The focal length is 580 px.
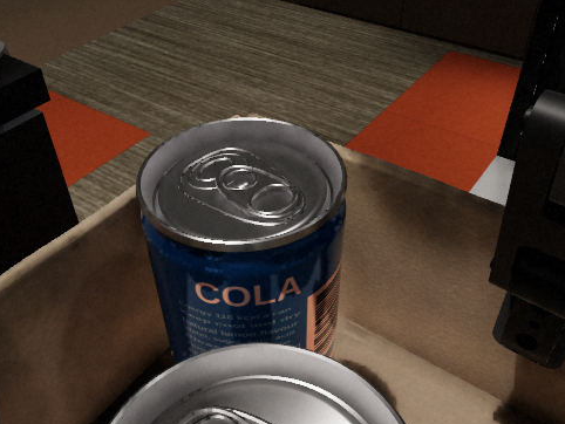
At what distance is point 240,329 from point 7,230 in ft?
1.22

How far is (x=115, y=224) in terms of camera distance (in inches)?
8.08

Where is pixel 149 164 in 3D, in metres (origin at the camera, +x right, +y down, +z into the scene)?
(-0.034, -0.012, 0.148)

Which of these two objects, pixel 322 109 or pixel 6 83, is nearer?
pixel 6 83

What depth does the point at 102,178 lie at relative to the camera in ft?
5.06

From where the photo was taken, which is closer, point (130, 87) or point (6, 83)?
point (6, 83)

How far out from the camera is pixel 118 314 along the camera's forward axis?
22.6 centimetres

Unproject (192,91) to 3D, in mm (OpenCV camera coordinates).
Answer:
(-291, -389, 1895)

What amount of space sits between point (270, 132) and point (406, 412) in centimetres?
13.7

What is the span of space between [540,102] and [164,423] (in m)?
0.09

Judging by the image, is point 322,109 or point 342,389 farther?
point 322,109

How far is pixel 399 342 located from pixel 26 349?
15.5cm

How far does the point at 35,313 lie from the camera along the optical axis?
0.619ft

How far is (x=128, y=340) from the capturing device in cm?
23.7

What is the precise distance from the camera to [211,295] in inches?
5.30

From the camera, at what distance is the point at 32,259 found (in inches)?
7.13

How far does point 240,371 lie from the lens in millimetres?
105
